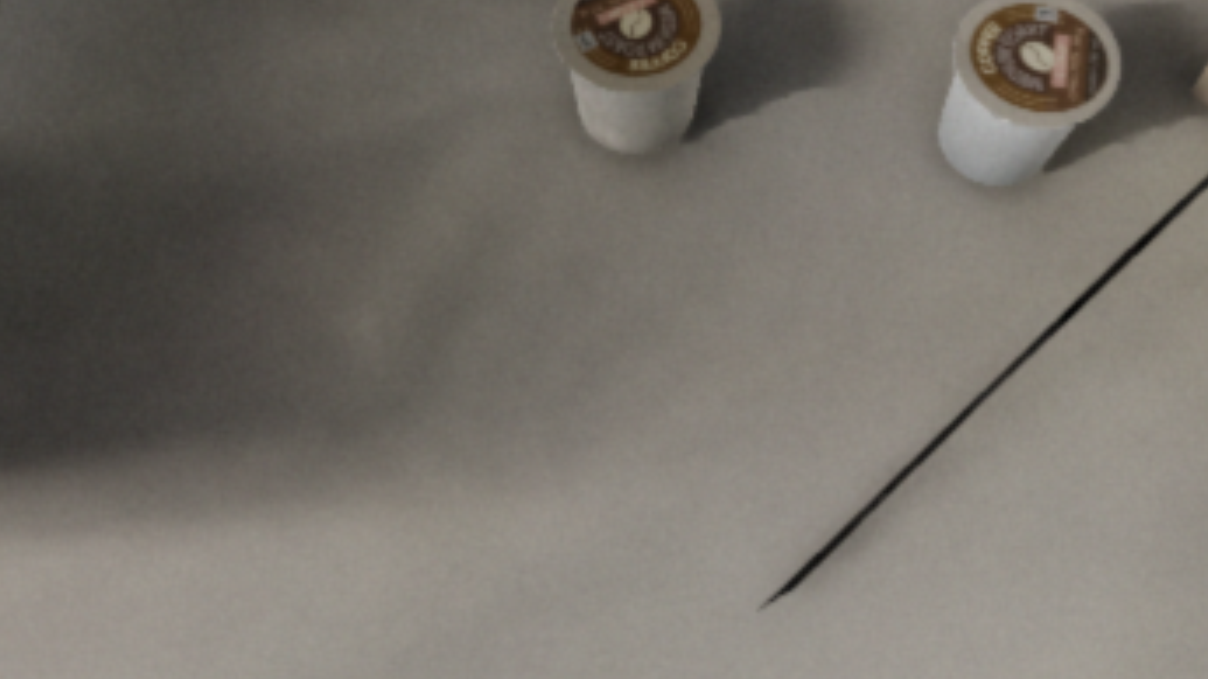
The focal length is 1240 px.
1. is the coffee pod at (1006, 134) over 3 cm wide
Yes.
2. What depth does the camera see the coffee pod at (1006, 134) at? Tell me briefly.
I'd say 35.9 cm.
